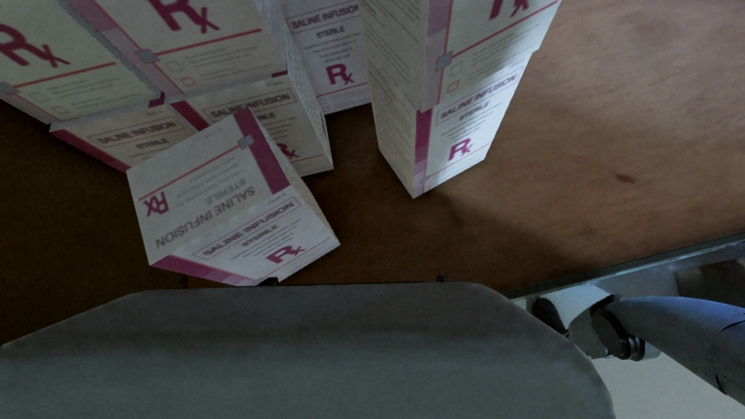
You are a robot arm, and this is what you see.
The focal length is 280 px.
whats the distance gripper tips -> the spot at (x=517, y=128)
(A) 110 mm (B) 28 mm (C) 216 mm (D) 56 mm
C
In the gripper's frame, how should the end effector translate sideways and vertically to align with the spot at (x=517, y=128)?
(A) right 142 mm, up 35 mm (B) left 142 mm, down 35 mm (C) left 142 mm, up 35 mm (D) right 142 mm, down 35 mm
A
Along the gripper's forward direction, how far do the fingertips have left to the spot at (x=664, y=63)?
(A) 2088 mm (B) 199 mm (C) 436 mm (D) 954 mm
B
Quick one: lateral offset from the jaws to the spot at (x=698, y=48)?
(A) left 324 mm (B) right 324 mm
B
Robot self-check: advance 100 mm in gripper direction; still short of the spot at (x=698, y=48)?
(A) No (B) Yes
B
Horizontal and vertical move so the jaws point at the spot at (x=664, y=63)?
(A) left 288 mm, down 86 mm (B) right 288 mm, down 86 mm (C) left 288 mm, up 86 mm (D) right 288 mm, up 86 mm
D
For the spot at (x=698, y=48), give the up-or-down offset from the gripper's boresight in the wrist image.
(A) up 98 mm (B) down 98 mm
A
